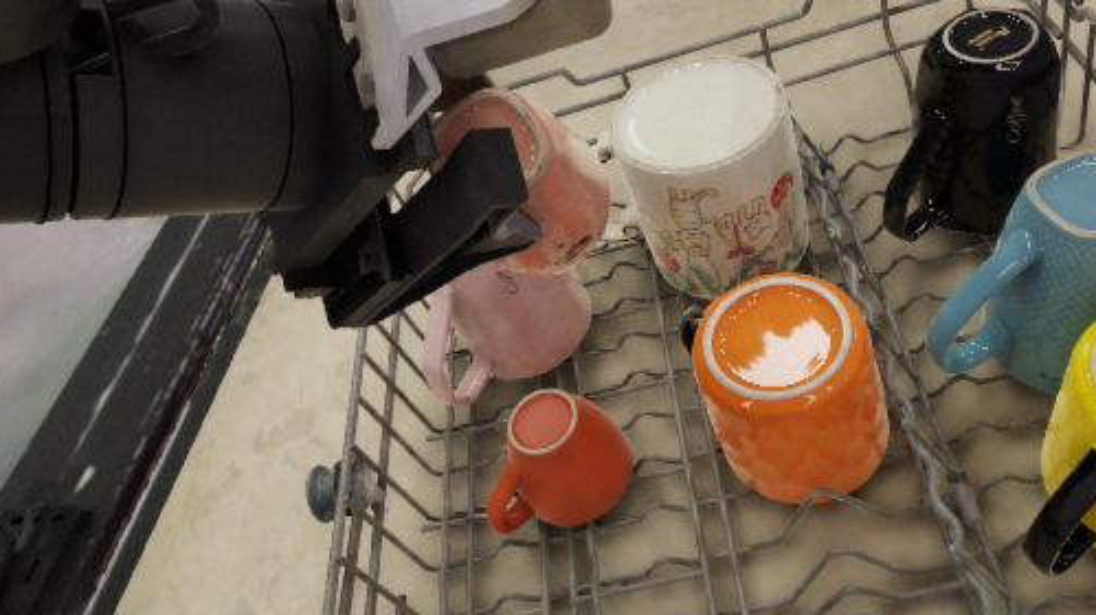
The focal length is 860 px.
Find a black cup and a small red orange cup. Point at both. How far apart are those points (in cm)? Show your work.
Black cup: at (958, 159), depth ~ 47.4 cm
Small red orange cup: at (556, 477), depth ~ 43.4 cm
Offset in the image plane ~ 27.3 cm
Depth offset = 47.4 - 43.4 = 4.0 cm
Distance = sqrt(offset in the image plane**2 + depth offset**2) = sqrt(27.3**2 + 4.0**2) = 27.6 cm
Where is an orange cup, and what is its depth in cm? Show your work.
Location: (826, 405)
Edges: (709, 419), (873, 359)
Size in the image = sqrt((873 - 709)**2 + (419 - 359)**2) = 175 px
Actual size ~ 8.3 cm
Depth = focal length * actual size / size in the image = 860 * 8.3 / 175 = 40.8 cm
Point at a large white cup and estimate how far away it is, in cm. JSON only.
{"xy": [675, 146], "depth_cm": 47.2}
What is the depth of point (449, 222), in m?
0.229
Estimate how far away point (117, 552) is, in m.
0.577
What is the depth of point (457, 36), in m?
0.170
